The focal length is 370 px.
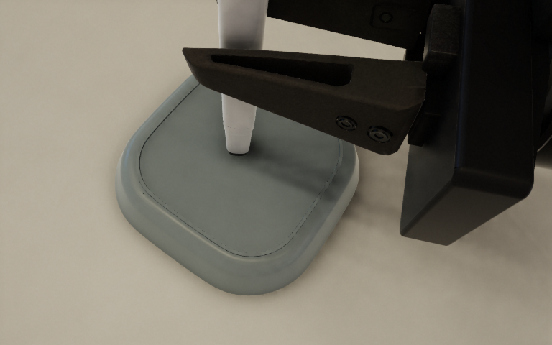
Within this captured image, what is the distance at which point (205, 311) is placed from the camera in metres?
0.200

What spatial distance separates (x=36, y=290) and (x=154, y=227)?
69 mm

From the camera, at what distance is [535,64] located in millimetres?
87

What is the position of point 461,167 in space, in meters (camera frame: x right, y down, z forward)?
(0.038, -0.001, 0.077)

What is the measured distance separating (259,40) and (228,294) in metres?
0.138

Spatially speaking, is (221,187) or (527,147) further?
(221,187)

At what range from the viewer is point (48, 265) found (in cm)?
20.0

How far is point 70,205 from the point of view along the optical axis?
212 mm

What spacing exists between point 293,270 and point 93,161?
0.135 m

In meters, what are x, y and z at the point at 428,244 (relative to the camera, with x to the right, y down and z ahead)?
(0.093, 0.043, 0.227)

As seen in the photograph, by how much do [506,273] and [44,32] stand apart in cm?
33.5

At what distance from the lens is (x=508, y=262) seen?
22.8cm

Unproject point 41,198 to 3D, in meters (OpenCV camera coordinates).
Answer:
(-0.133, 0.014, 0.212)

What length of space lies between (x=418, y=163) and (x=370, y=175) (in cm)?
12.8

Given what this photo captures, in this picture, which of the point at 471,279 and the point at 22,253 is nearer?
the point at 22,253

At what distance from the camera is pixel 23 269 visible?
0.197m

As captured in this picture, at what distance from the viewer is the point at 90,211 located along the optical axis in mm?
212

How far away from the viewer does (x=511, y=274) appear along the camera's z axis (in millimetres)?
226

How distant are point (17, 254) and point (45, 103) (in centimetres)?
9.4

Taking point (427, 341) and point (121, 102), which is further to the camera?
point (121, 102)

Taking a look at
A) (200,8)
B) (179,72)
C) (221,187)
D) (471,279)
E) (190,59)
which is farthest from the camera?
(200,8)

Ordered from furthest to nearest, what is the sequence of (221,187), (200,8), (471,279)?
1. (200,8)
2. (471,279)
3. (221,187)

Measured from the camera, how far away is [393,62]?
10.4 centimetres
